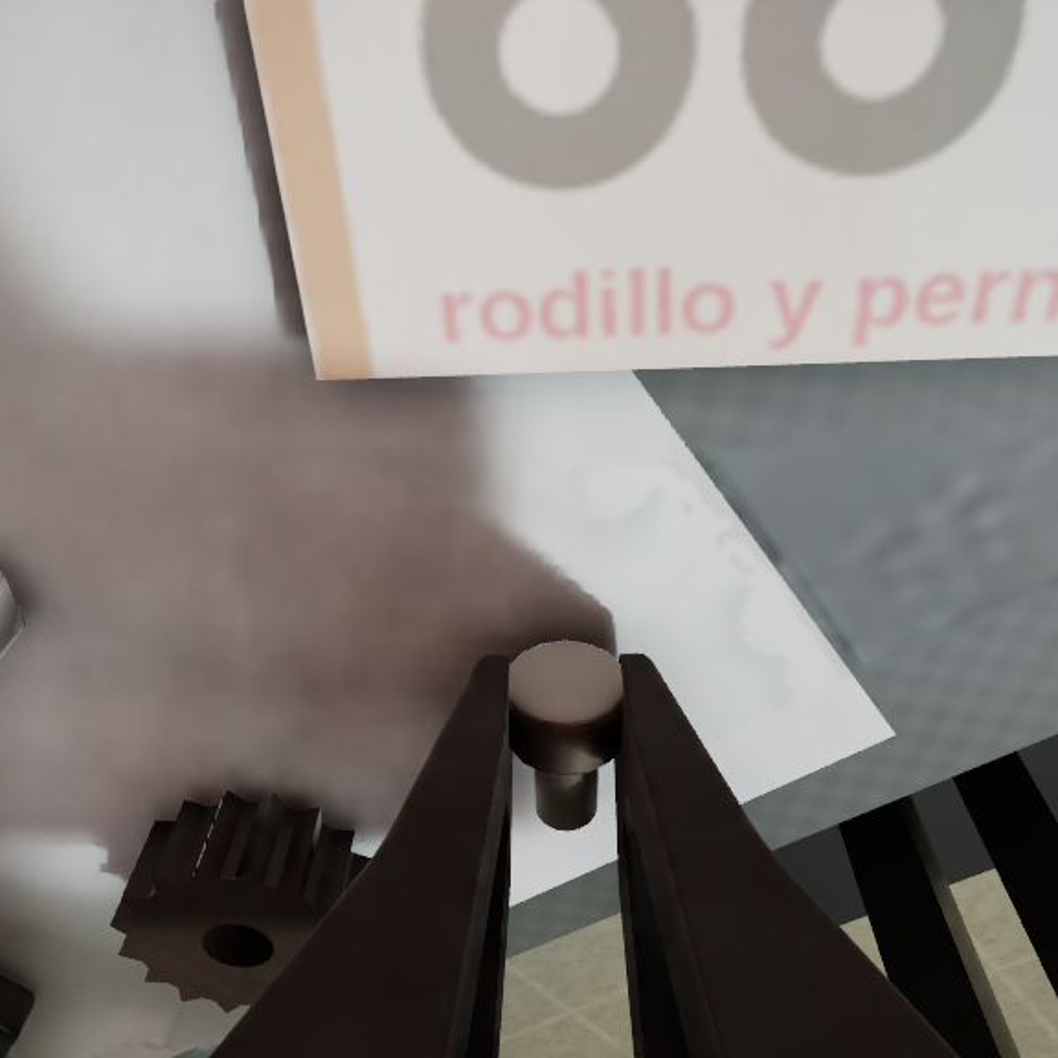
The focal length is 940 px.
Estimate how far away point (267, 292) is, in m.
0.086
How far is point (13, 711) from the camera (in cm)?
11.5
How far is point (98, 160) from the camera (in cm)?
8.0
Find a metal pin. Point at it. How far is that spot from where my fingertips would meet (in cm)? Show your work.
Where the fingertips would meet: pixel (563, 690), depth ~ 10.6 cm
Metal pin: pixel (574, 728), depth ~ 9.2 cm
Ahead = object depth - fingertip depth = 9.2 - 10.6 = -1.4 cm
Right of the fingertips ~ 0.1 cm
Down from the fingertips ~ 0.1 cm
Distance = sqrt(ahead**2 + right**2 + down**2) = sqrt((-1.4)**2 + 0.1**2 + 0.1**2) = 1.4 cm
